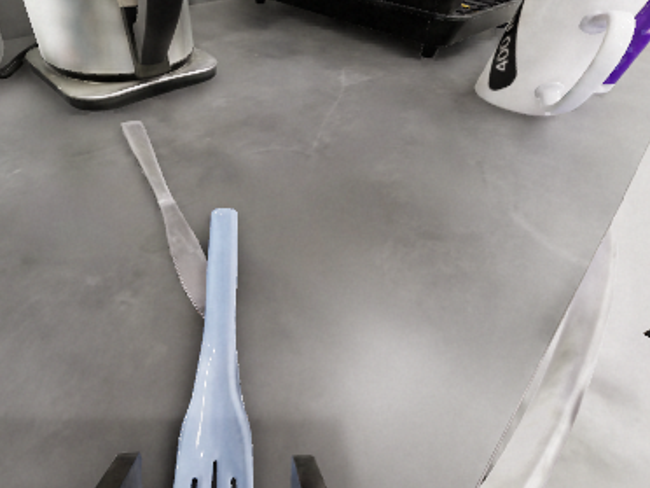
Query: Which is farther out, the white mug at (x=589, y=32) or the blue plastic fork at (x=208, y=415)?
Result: It's the white mug.
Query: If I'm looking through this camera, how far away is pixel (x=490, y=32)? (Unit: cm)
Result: 60.9 cm or so.
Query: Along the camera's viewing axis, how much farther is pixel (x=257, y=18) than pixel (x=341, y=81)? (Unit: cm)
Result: Something like 13.0 cm.
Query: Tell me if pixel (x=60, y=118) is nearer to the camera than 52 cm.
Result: yes
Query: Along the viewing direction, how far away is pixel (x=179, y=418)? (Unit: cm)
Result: The depth is 12.3 cm.
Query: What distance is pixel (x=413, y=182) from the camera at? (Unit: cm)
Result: Around 27.8 cm.
